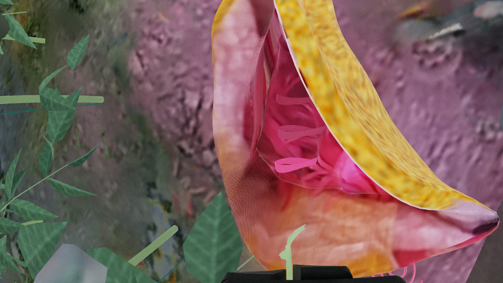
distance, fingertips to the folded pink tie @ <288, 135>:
21.6 cm
